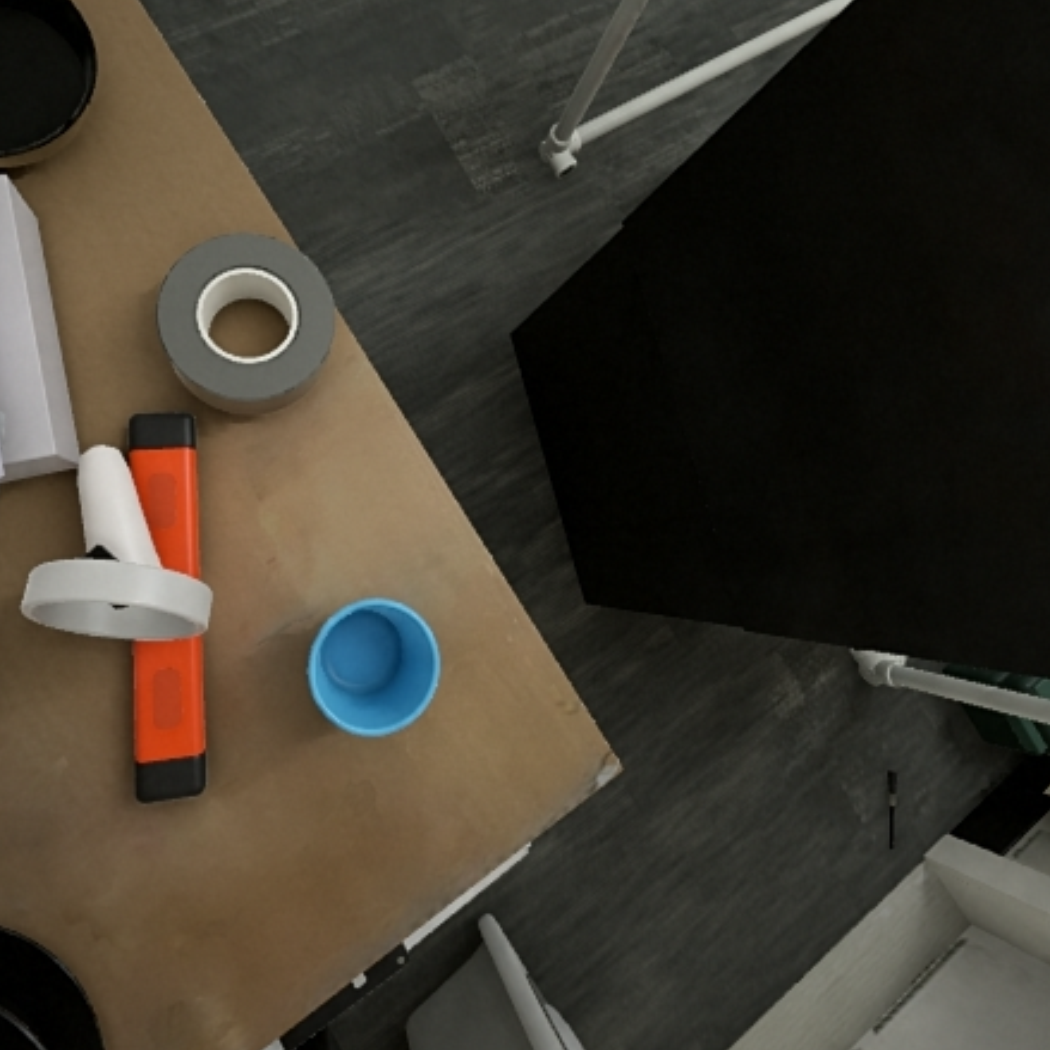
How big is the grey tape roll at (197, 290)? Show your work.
True size ≈ 11.8 cm
Edge pixels: (245, 232), (245, 413)
Size in the image = 413 − 232 = 181 px
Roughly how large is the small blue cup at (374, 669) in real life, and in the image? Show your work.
True size ≈ 7.7 cm
Edge pixels: (374, 597), (374, 736)
Size in the image = 736 − 597 = 139 px
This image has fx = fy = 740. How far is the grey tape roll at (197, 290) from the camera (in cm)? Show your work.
Distance from the camera = focal length × true size ÷ size in the image = 740 × 11.8 ÷ 181 = 48.2 cm
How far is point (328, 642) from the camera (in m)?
0.49
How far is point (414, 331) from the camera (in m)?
1.29
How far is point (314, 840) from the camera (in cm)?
47.7
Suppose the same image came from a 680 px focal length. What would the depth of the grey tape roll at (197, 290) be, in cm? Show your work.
Distance from the camera = focal length × true size ÷ size in the image = 680 × 11.8 ÷ 181 = 44.3 cm
